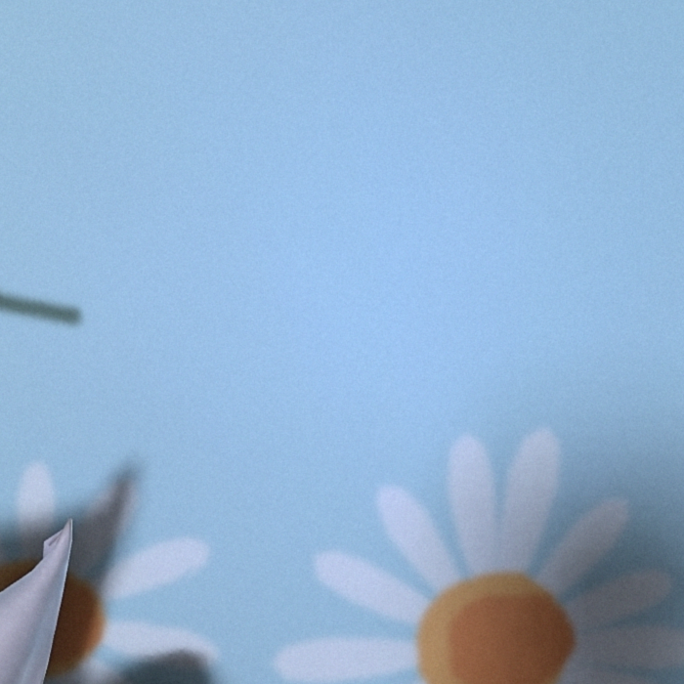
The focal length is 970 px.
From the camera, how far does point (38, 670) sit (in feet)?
0.370

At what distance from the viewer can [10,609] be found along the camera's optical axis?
0.102 m

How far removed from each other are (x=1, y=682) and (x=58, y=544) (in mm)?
14

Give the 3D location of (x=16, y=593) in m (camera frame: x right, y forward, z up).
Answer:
(-0.033, 0.104, -0.026)

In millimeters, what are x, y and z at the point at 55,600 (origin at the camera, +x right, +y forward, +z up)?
(-31, 109, -28)

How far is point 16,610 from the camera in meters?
0.102

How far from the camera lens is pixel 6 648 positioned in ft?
0.330

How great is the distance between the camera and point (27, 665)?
0.107m

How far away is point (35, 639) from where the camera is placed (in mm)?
106

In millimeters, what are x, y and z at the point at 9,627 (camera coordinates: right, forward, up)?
(-33, 101, -28)

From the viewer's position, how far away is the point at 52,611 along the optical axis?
110mm

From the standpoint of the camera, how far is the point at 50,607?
108 mm

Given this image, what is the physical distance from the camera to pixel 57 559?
4.18 inches
